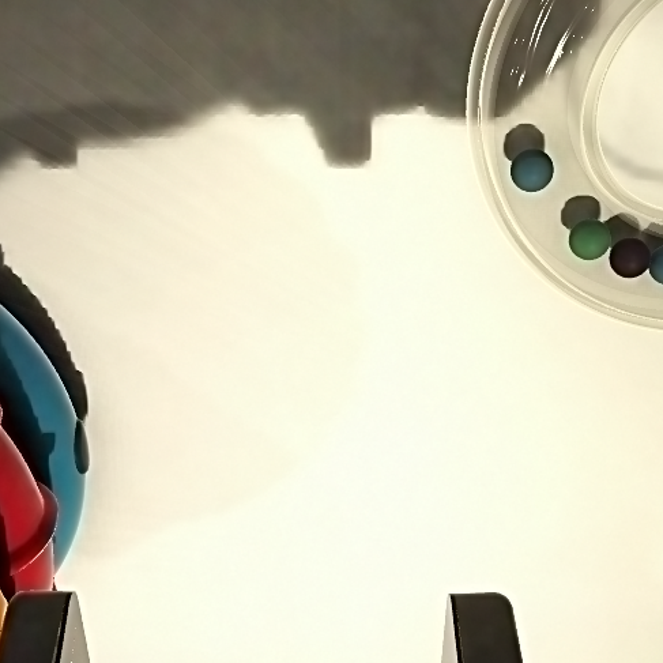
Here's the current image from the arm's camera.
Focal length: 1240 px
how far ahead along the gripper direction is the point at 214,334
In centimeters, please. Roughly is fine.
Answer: 10 cm along the approach axis.
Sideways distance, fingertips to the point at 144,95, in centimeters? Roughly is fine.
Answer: 2 cm to the left or so.
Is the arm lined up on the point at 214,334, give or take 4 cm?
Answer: yes
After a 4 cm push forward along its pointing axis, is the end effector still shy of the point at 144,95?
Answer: yes
